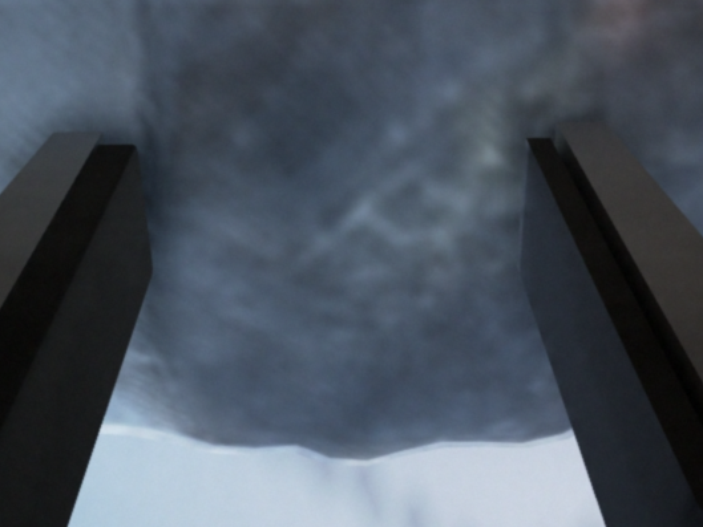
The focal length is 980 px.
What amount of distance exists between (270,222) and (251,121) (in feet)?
0.033

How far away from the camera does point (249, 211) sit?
9.2cm

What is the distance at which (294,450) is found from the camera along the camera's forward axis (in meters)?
0.122

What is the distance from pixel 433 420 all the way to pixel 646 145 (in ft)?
0.137

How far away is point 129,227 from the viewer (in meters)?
0.077

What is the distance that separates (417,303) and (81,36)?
0.137 ft

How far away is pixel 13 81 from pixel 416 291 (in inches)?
1.71

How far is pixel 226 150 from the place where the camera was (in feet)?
0.292

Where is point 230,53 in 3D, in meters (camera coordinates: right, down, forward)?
(-0.010, -0.018, 0.085)

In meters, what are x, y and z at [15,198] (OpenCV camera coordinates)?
(-0.024, -0.005, 0.070)

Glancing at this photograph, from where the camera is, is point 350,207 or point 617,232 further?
point 350,207

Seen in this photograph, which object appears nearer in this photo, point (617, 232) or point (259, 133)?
point (617, 232)

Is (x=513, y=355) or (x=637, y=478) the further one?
(x=513, y=355)

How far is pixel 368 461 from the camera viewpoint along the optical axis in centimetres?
12.3

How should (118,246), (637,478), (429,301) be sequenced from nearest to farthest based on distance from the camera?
(637,478) < (118,246) < (429,301)

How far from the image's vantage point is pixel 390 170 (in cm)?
9.0

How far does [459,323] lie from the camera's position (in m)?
0.104

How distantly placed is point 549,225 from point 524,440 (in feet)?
0.180

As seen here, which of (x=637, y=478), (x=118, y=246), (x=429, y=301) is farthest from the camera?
(x=429, y=301)

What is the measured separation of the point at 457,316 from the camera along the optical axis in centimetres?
10.3

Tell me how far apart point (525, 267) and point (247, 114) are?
0.092 ft

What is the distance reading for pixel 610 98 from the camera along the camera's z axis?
0.087m

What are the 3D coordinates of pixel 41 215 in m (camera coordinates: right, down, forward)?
(-0.021, -0.003, 0.068)
